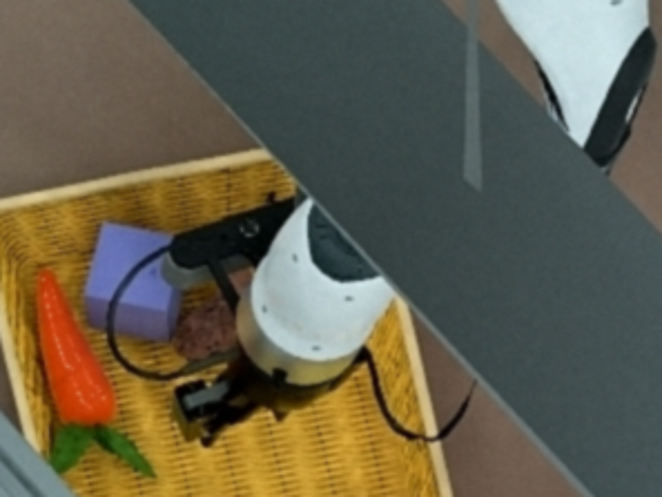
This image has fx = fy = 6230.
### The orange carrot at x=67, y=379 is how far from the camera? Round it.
about 15 feet

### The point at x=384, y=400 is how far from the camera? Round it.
about 14 feet

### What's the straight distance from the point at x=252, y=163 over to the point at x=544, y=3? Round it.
about 2 feet

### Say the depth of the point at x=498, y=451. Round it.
about 15 feet

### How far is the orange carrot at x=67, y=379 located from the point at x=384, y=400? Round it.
about 1 foot

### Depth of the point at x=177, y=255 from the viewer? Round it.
about 14 feet

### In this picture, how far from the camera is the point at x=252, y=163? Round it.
about 15 feet

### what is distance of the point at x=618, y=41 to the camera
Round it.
about 13 feet

